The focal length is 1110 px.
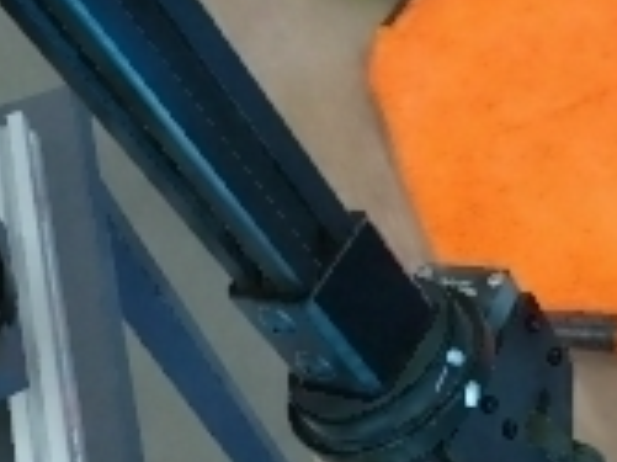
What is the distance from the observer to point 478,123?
520mm

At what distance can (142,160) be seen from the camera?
208 millimetres

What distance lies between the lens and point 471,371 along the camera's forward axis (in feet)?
0.75

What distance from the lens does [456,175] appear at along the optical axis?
50.5 cm

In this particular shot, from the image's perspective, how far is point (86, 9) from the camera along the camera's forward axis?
182 mm

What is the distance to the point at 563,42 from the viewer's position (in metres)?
0.54

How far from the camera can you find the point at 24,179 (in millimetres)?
523

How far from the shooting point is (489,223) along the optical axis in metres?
0.48
